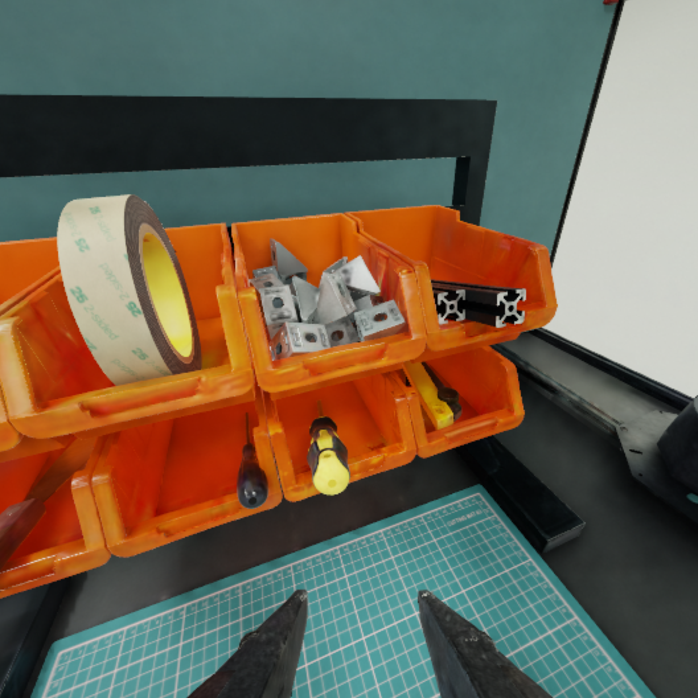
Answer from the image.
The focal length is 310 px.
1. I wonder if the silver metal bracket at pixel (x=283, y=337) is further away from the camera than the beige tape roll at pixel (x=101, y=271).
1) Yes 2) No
1) Yes
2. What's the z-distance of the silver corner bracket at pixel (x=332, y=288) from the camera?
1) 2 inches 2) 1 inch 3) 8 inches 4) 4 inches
3) 8 inches
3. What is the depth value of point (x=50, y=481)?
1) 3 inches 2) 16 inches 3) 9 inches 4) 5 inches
3) 9 inches
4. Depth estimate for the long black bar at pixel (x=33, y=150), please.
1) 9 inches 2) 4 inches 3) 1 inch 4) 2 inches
1) 9 inches
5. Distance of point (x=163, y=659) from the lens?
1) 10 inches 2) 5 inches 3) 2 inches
1) 10 inches
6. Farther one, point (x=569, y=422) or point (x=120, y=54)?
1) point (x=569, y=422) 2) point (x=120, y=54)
1) point (x=569, y=422)
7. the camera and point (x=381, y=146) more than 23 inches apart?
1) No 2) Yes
1) No
